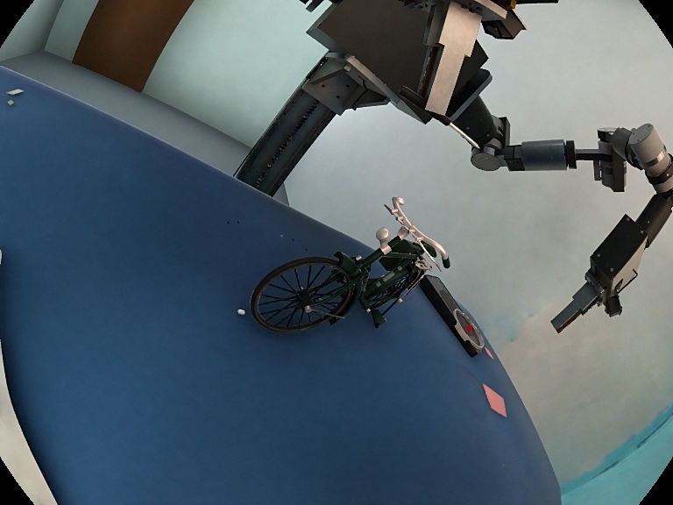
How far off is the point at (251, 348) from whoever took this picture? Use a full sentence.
The z-distance from the camera to the point at (251, 348) is 15 cm.
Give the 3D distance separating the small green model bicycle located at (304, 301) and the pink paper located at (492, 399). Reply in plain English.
Straight-line distance, the small green model bicycle located at (304, 301) to the pink paper located at (492, 399): 34 cm.
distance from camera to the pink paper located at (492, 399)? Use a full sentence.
In camera coordinates, the pink paper located at (492, 399) has a depth of 31 cm.
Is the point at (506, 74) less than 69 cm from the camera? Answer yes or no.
no
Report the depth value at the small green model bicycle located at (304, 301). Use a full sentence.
The distance between the lens and the small green model bicycle located at (304, 301) is 16 cm.
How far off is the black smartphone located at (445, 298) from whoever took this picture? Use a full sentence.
The range from the camera to the black smartphone located at (445, 298) is 44 cm.
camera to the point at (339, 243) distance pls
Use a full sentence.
The point at (339, 243) is at a depth of 35 cm.
